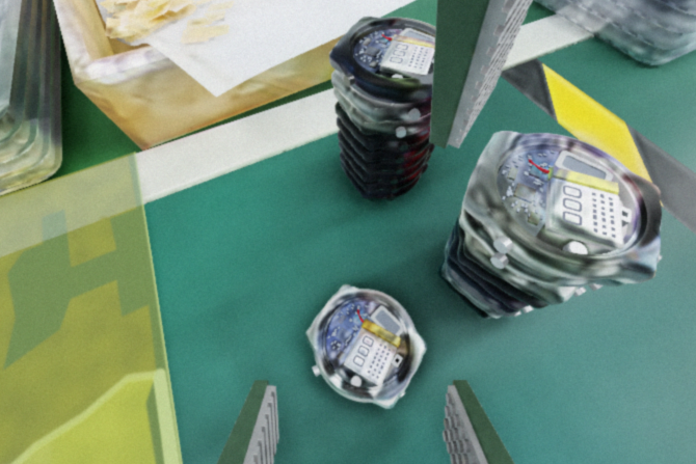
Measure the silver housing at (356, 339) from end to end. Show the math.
True size ≈ 4.6 cm
Edges: (319, 311), (410, 379)
Size in the image = √((410 − 319)² + (379 − 311)²) = 114 px
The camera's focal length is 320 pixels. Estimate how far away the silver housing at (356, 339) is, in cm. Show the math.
Depth = focal length × true size ÷ size in the image = 320 × 4.6 ÷ 114 = 12.9 cm
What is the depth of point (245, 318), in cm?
15.0
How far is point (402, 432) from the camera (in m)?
0.127
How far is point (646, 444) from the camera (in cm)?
12.5
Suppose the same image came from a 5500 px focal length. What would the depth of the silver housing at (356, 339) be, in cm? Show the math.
Depth = focal length × true size ÷ size in the image = 5500 × 4.6 ÷ 114 = 221.9 cm
